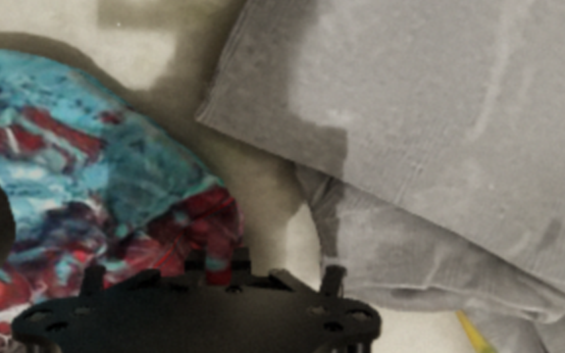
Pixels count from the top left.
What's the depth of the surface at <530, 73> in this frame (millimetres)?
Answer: The camera is 139 mm from the surface at <530, 73>.
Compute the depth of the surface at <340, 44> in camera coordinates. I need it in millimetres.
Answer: 134 mm or so.
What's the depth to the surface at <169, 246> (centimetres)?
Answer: About 16.4 cm from the camera.
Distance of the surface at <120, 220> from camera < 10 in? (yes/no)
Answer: yes
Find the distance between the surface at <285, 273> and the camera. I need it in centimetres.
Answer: 13.4 cm.
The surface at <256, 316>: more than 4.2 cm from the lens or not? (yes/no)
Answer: yes
